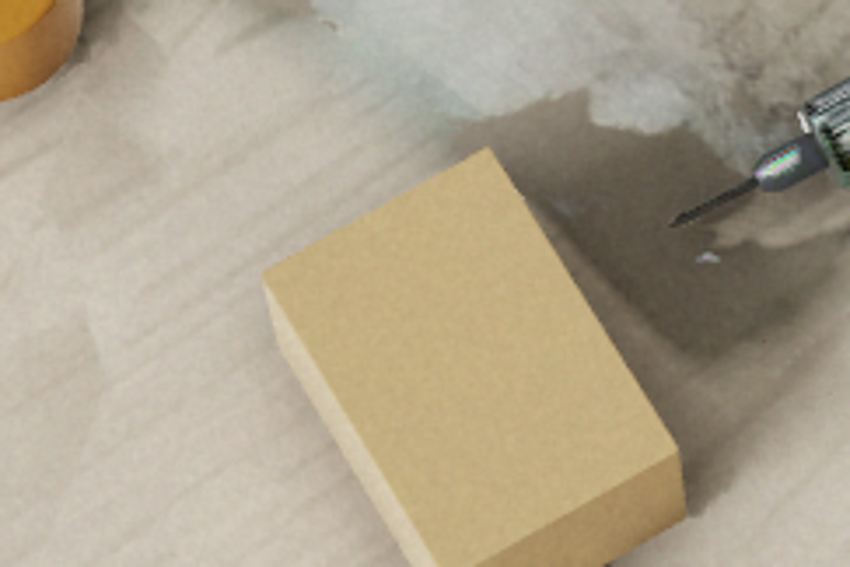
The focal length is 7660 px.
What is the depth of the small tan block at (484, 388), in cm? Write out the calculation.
Actual size: about 5.1 cm
Edge pixels: (353, 468), (598, 320)
Size in pixels = sqrt((598 - 353)^2 + (468 - 320)^2) = 286 px
Depth = focal length * actual size / size in pixels = 7660 * 5.1 / 286 = 136.6 cm
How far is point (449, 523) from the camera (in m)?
1.30
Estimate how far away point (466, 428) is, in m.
1.31
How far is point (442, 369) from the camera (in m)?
1.31
